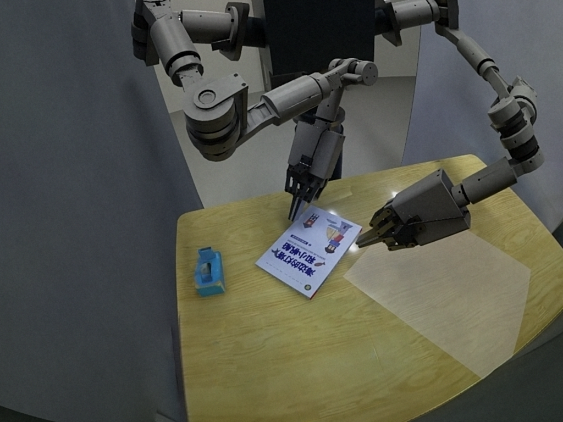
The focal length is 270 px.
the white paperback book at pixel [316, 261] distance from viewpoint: 21.3 in
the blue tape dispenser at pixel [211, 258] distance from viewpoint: 22.2 in
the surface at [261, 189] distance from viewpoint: 74.1 in
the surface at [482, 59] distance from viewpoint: 17.0 in
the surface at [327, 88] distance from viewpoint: 15.9 in
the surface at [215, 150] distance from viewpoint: 13.2 in
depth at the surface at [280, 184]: 74.6 in
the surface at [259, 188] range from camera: 74.3 in
